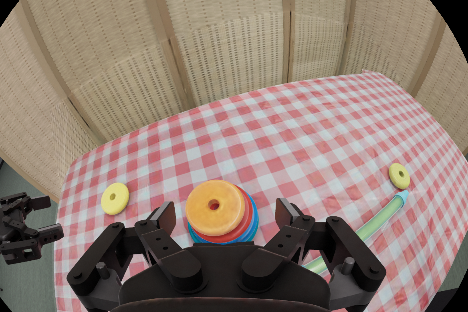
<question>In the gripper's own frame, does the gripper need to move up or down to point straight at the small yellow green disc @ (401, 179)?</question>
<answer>Down.</answer>
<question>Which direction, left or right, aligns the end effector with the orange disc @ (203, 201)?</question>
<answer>Left.</answer>
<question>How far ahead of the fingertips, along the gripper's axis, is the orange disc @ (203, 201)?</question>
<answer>About 98 millimetres.</answer>
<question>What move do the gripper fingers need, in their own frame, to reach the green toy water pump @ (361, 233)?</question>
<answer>Right: 219 millimetres / down: 84 millimetres / forward: 53 millimetres.</answer>
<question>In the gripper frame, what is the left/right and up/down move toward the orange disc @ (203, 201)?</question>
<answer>Left: 31 millimetres / down: 34 millimetres.</answer>
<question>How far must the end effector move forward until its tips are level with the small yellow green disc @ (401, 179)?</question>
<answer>About 115 millimetres.</answer>
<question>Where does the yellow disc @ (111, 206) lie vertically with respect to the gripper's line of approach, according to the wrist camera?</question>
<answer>Down: 79 millimetres.</answer>
